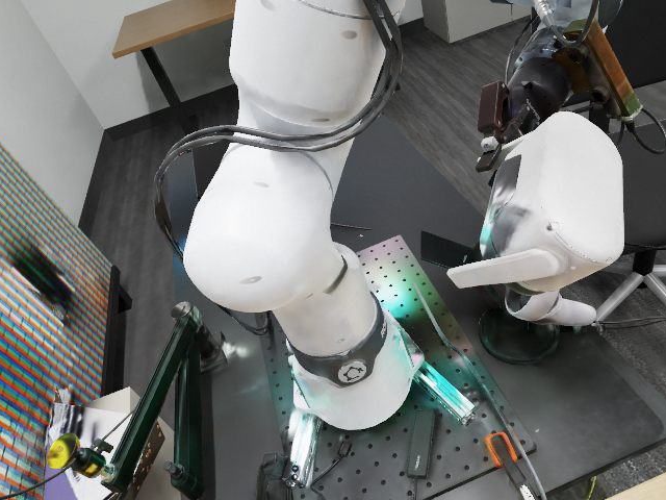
Prompt: How far does the camera sit from the spot at (x=513, y=449), in cm? No need to be exact. Digits only.
Response: 60

Prompt: How much distance separates the camera from the slim dark box at (x=421, y=467), in cm? No need to be exact. Digits only.
Response: 60

Prompt: Which one is deeper in the image, the spot at (x=260, y=259) or the spot at (x=388, y=21)?
Response: spot at (x=260, y=259)

Prompt: Give me the depth of the spot at (x=630, y=171). In cm, please. No need to be exact. Digits only.
Response: 127

